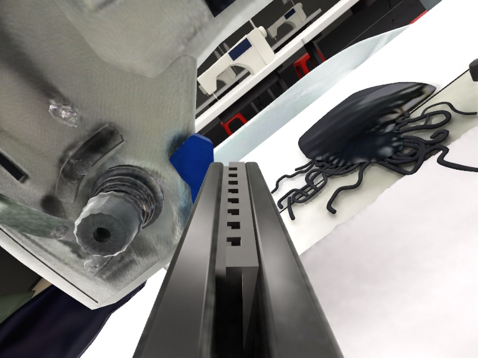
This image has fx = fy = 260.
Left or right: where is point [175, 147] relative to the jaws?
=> For point [175, 147], it's left.
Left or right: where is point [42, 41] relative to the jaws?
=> For point [42, 41], it's left.
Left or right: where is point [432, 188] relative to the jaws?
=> For point [432, 188], it's right.
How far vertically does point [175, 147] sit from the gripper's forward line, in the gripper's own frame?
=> I'd say 0.5 centimetres up.
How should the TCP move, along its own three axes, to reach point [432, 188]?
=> Move the gripper 12.1 centimetres right, 3.4 centimetres down and 7.9 centimetres forward.
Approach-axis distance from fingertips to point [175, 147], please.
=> Close to 3.8 centimetres.
